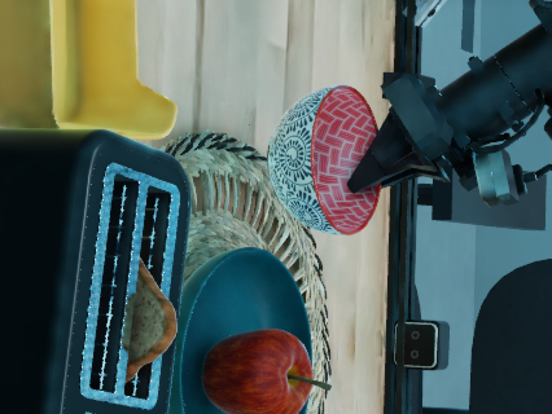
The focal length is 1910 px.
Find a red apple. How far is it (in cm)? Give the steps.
Location: (239, 383)
Opposite edges: (202, 371), (312, 371)
Span in the image = 312 - 202 = 110 px
Physical span ~ 8.7 cm
Distance = focal length * physical span / span in the image = 1910 * 8.7 / 110 = 151.1 cm
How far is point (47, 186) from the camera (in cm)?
117.1
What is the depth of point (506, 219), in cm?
228.8
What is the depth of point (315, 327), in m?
1.692
